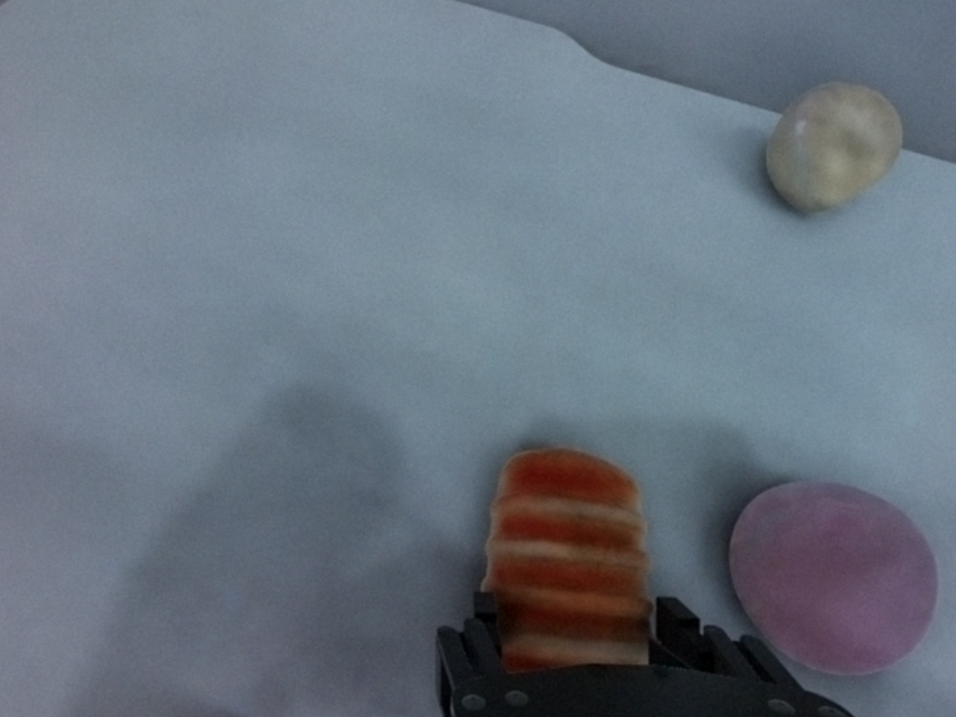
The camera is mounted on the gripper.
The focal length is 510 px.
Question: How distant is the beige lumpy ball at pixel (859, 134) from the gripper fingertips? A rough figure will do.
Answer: 28 centimeters

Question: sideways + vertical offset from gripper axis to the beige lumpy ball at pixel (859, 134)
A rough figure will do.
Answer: right by 17 centimeters / up by 21 centimeters

